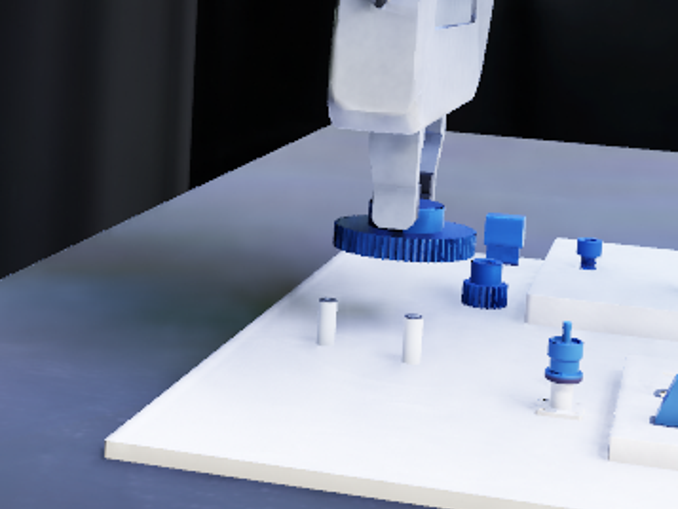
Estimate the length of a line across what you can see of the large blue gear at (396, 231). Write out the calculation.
Physical span ≈ 6.2 cm
Opposite edges: (334, 231), (474, 231)
Span in the image = 474 − 334 = 140 px
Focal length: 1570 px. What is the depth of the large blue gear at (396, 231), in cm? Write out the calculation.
Depth = focal length × physical span / span in the image = 1570 × 6.2 / 140 = 69.5 cm
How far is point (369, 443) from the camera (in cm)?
53.3
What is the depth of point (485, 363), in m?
0.644
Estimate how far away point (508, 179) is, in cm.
120.1
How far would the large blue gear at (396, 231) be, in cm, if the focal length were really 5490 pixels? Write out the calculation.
Depth = focal length × physical span / span in the image = 5490 × 6.2 / 140 = 243.1 cm
